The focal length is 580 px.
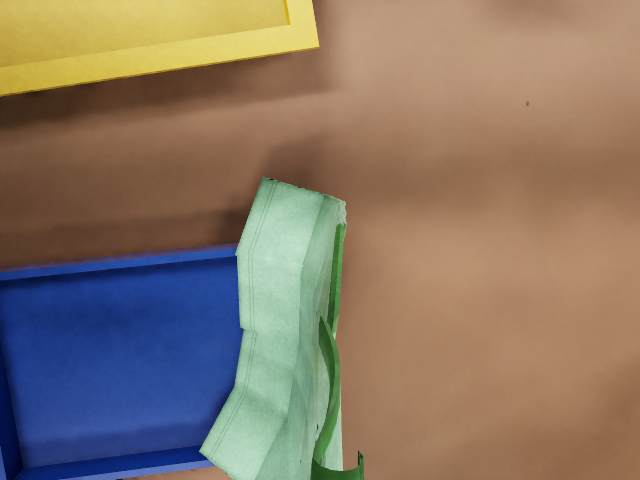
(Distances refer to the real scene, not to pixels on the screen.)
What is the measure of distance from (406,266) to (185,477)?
33.6 cm

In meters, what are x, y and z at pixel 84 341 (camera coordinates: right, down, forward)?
(-0.245, 0.106, 0.613)

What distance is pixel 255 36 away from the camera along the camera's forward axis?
0.510 metres

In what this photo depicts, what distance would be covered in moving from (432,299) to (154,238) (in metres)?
0.303

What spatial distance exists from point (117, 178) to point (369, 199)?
259 mm

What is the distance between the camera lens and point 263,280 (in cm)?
56.3

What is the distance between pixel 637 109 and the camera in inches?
24.27

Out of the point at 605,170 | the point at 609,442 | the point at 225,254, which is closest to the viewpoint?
the point at 225,254

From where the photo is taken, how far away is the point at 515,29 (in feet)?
1.964

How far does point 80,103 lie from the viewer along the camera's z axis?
0.586m

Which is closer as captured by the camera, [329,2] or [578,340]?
[329,2]

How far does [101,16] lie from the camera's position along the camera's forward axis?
0.572 metres

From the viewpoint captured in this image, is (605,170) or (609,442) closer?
(605,170)

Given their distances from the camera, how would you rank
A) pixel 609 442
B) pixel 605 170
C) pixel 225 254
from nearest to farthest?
pixel 225 254 < pixel 605 170 < pixel 609 442

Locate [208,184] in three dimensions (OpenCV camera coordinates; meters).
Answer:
(-0.115, -0.057, 0.603)

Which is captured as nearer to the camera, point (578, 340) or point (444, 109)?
point (444, 109)

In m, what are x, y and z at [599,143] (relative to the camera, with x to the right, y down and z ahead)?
(0.305, -0.105, 0.619)

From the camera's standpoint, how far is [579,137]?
2.025 feet

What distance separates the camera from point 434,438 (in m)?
0.654

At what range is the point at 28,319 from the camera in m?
0.607

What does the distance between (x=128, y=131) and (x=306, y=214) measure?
20.4cm

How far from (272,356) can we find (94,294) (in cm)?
19.6

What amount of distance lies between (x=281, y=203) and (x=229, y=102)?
12.3 centimetres
